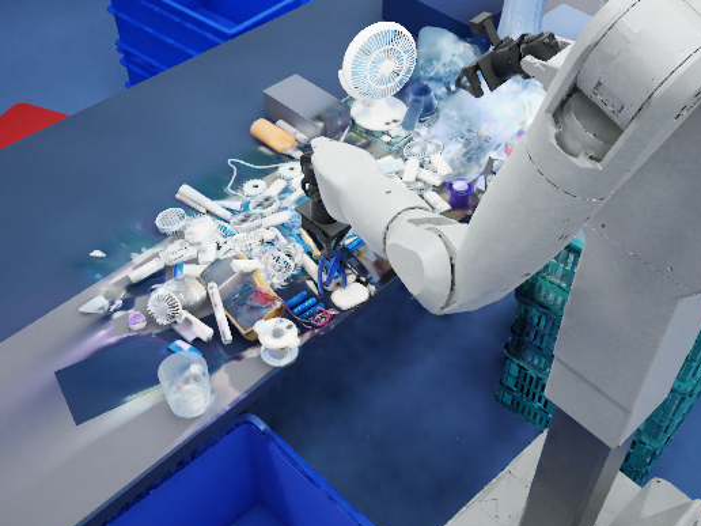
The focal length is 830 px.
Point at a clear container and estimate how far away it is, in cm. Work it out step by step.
Location: (174, 373)
Edges: (178, 352), (194, 417)
Apparent span = sqrt((194 - 178)^2 + (417 - 352)^2) = 67 px
Physical span ≈ 11.3 cm
Depth = focal length * physical span / apparent span = 830 * 11.3 / 67 = 140.0 cm
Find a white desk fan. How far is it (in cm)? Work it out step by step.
Location: (371, 112)
Edges: (365, 129), (385, 22)
Apparent span = sqrt((385 - 365)^2 + (129 - 22)^2) = 109 px
Physical span ≈ 25.2 cm
Depth = focal length * physical span / apparent span = 830 * 25.2 / 109 = 191.9 cm
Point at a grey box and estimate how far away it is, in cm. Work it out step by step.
Location: (285, 102)
Edges: (269, 88), (343, 132)
Apparent span = sqrt((343 - 269)^2 + (132 - 88)^2) = 86 px
Physical span ≈ 20.7 cm
Depth = focal length * physical span / apparent span = 830 * 20.7 / 86 = 199.8 cm
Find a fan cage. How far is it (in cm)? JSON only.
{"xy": [182, 216], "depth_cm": 170.2}
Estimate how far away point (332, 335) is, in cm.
157.8
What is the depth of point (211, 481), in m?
1.581
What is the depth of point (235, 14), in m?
3.059
